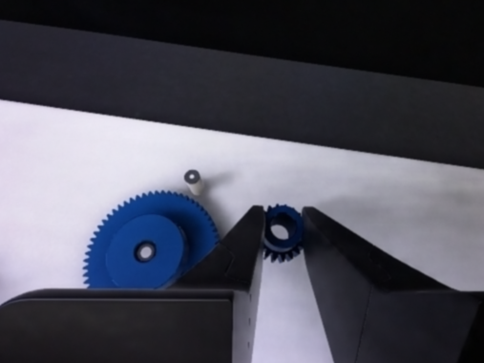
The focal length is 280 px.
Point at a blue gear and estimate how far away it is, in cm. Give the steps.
Location: (279, 251)
Edge pixels: (283, 205), (283, 261)
Apparent size = 261 - 205 = 56 px
Real size ≈ 2.2 cm
Depth = focal length * real size / apparent size = 280 * 2.2 / 56 = 11.0 cm
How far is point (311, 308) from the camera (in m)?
0.134
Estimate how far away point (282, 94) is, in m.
0.195
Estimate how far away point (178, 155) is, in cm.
16.4
